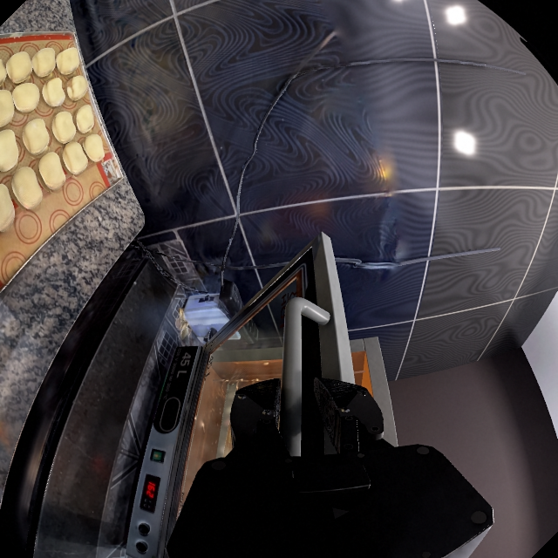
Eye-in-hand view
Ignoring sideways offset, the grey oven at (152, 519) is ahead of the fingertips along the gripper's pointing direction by 7.7 centimeters.
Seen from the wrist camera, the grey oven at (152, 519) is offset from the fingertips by 23.8 centimeters to the left.
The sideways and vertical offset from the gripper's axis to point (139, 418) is 30.5 centimeters to the left and 20.6 centimeters down.
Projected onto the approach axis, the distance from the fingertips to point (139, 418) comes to 23.1 centimeters.
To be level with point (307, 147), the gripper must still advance 24.9 centimeters.
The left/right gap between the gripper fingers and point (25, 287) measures 35.1 centimeters to the left.
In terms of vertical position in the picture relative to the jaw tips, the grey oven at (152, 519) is further down.
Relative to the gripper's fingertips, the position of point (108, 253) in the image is higher.
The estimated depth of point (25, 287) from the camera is 22.7 centimeters.
